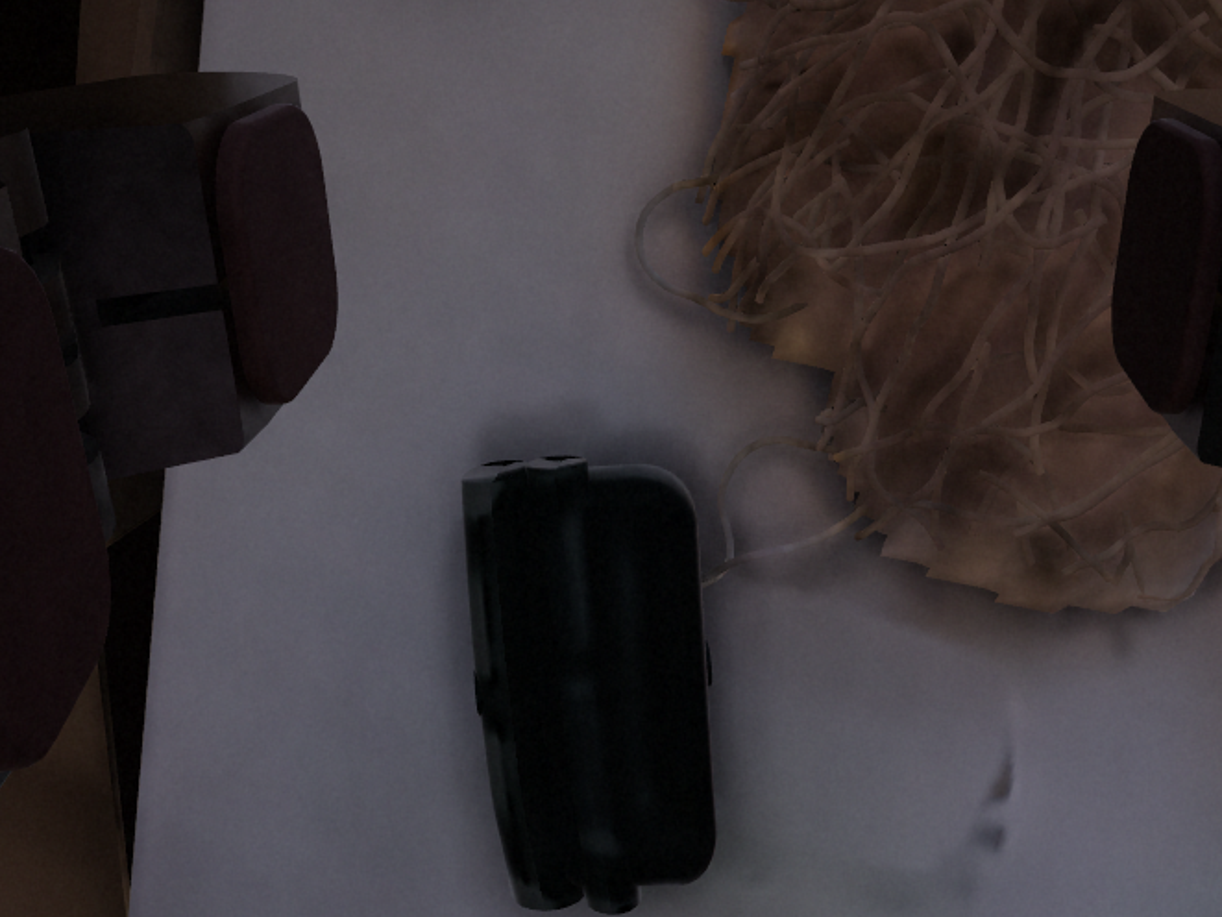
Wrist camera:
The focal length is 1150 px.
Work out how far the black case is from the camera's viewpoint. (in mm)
262
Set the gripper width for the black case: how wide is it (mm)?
54
